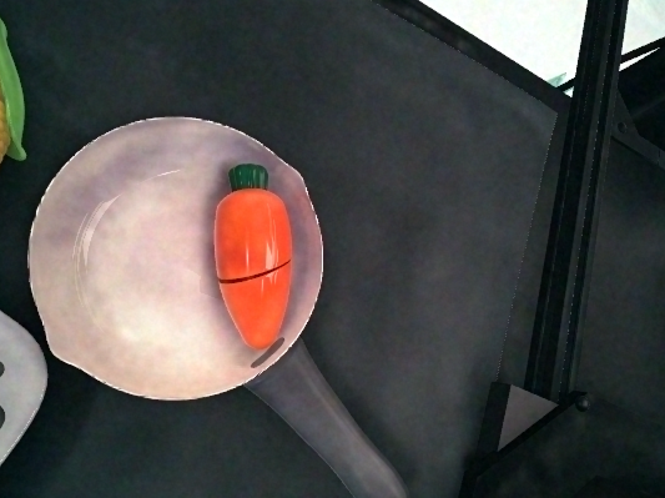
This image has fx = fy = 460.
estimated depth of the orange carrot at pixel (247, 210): 195mm.
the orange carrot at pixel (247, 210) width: 33mm.
